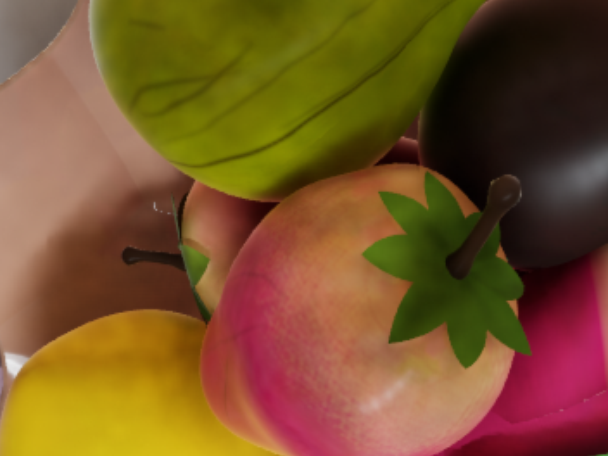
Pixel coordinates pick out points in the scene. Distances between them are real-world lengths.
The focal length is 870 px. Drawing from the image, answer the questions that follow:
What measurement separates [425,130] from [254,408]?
63 millimetres

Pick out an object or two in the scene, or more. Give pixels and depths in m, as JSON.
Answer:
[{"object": "pink-yellow fruit", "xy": [410, 346], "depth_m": 0.132}]

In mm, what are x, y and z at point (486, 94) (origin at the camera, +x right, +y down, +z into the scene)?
(33, -24, 155)

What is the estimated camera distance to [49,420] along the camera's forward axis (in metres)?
0.179

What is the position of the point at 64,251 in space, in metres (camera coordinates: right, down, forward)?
(-0.061, 0.006, 0.224)

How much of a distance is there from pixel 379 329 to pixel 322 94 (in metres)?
0.040

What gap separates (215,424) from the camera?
184 millimetres

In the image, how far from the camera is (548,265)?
0.545ft

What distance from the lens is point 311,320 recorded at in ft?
0.440

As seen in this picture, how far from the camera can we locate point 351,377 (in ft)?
0.436

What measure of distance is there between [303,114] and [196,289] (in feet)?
0.230

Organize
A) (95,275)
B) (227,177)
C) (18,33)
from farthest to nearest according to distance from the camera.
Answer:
(18,33)
(95,275)
(227,177)

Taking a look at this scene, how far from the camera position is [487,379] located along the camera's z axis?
0.139 metres

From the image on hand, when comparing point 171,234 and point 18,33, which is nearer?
point 171,234

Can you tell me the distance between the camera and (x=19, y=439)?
0.181m

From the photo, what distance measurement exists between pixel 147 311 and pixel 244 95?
0.264 feet

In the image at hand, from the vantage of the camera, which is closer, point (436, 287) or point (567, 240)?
point (436, 287)

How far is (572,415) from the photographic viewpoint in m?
0.152
